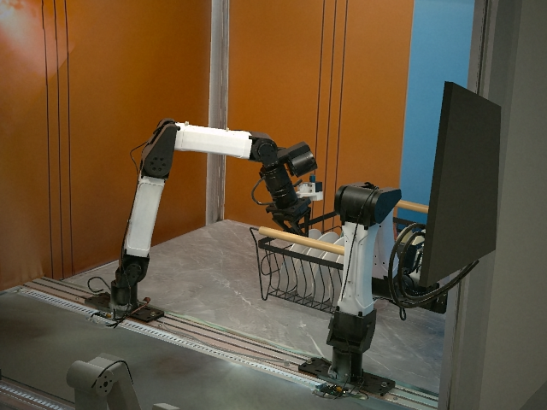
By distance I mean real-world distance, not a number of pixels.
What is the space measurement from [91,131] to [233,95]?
575mm

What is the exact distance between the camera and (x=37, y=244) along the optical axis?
2.613 m

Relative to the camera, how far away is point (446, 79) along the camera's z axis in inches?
107.52

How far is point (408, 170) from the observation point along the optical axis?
2850 mm

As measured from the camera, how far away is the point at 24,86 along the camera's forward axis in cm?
247.8

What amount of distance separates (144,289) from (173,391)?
0.601 m

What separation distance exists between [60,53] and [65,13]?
0.100 m

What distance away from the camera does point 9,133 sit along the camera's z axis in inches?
97.22

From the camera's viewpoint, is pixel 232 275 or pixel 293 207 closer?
pixel 293 207

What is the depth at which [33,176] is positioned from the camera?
2561 millimetres

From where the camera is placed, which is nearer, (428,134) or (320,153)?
(428,134)

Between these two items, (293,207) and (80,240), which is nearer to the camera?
(293,207)

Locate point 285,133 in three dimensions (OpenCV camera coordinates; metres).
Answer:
(0.037, -0.213, 3.050)

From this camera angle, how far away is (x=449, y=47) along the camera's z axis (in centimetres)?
270.8

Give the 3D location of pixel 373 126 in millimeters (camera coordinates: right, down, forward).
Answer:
(281, -221, 2884)

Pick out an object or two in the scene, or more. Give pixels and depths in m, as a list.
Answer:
- black dish rack [291,237]: 2.394 m

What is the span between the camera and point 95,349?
2203mm

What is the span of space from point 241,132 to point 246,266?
0.517 meters
